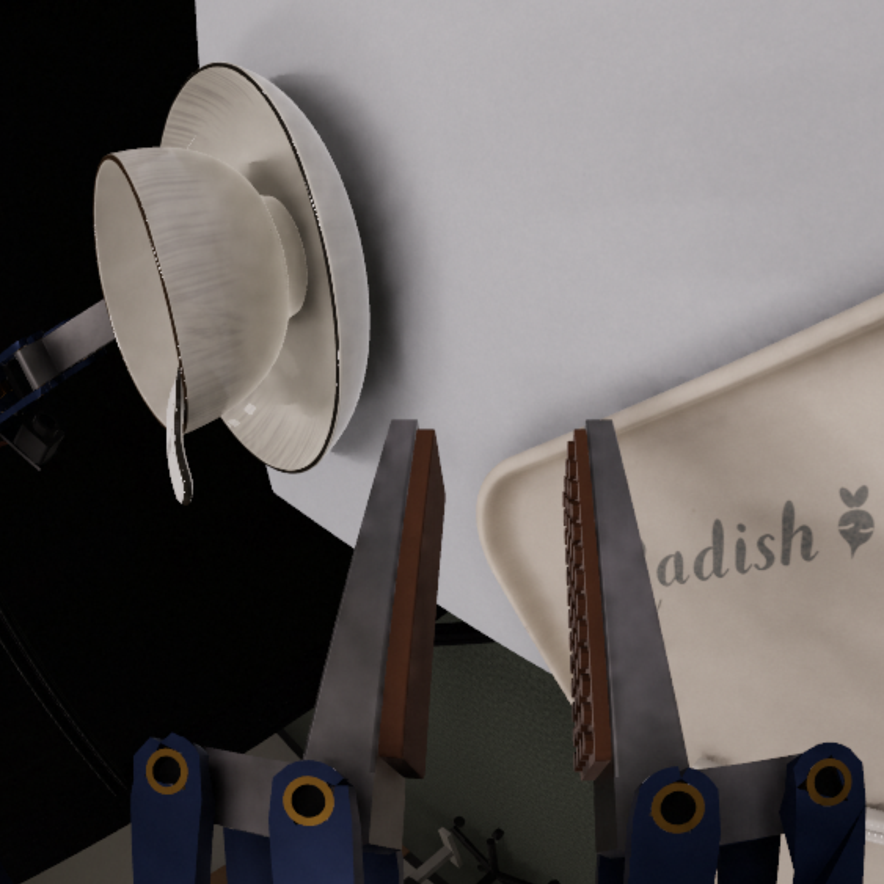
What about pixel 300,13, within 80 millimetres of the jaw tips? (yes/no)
No
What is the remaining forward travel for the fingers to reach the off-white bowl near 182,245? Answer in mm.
85 millimetres
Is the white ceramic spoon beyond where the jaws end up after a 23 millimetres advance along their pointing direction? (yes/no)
Yes
